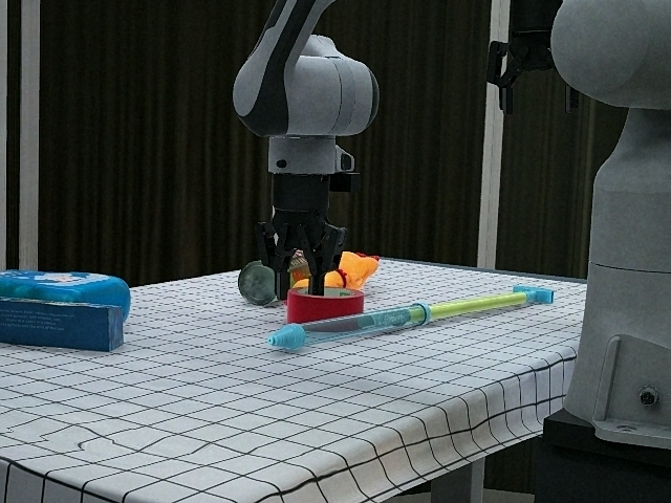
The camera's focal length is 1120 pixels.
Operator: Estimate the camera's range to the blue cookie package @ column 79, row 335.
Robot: Estimated at 1.26 m.
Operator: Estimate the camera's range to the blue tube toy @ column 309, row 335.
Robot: Roughly 1.31 m from the viewpoint.
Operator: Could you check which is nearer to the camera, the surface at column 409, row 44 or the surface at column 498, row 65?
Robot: I'd say the surface at column 498, row 65.
